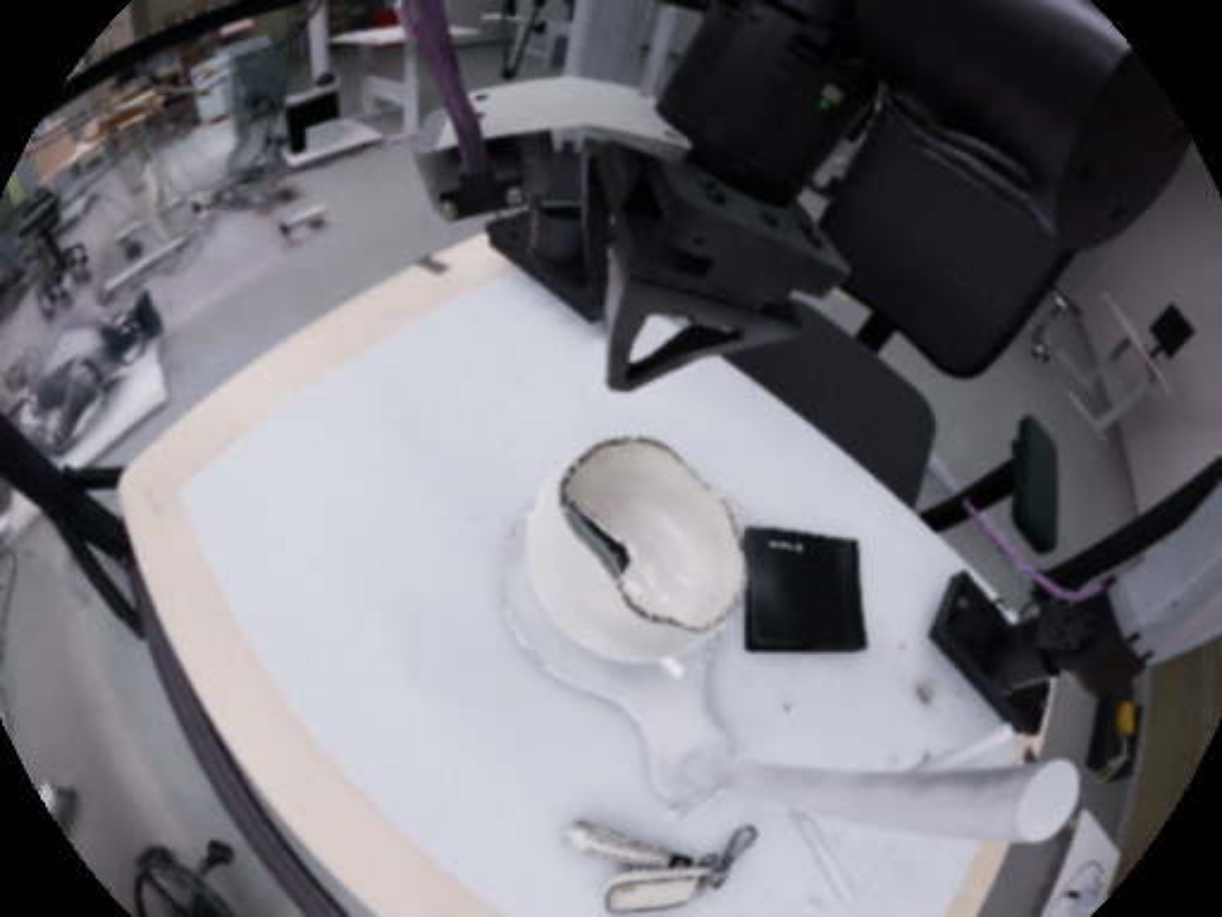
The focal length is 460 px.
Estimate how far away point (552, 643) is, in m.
0.282
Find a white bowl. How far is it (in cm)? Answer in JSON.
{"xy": [607, 517], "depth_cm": 32.6}
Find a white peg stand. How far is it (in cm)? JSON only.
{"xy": [674, 729], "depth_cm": 26.3}
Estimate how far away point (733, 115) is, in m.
0.096
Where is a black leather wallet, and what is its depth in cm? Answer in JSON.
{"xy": [812, 593], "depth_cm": 32.8}
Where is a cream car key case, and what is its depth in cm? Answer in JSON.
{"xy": [626, 891], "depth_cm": 20.1}
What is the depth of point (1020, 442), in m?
0.466
